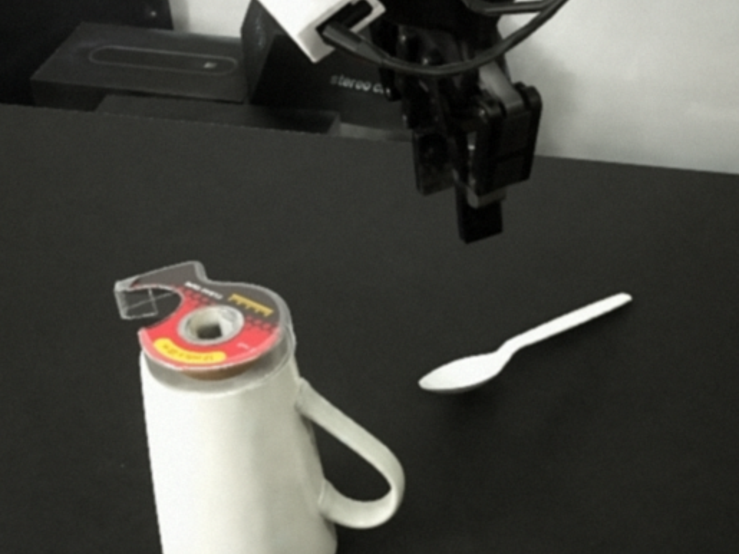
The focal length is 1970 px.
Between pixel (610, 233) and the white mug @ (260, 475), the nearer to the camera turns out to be the white mug @ (260, 475).
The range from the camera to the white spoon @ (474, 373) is 1.068 m.
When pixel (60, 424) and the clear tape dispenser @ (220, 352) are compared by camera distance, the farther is pixel (60, 424).
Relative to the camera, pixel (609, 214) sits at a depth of 1.184 m.
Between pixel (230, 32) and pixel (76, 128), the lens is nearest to pixel (76, 128).
